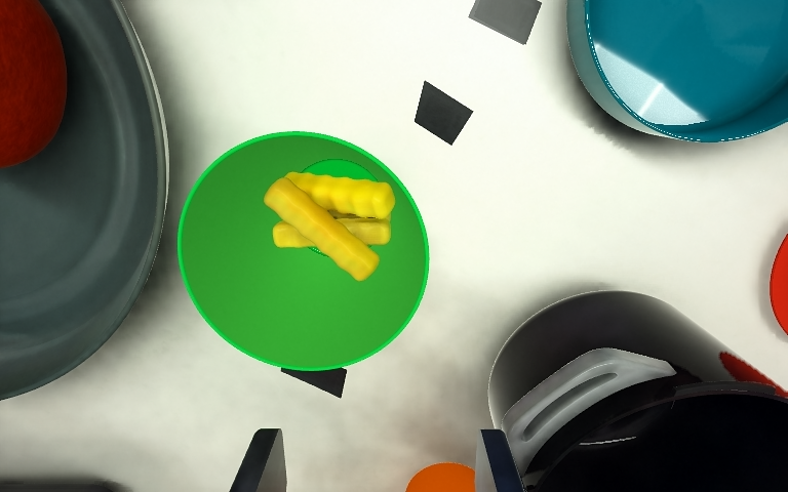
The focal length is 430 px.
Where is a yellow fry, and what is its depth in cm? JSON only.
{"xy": [298, 200], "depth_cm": 16.9}
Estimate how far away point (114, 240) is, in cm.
21.0
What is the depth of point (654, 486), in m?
0.217
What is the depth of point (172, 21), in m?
0.188
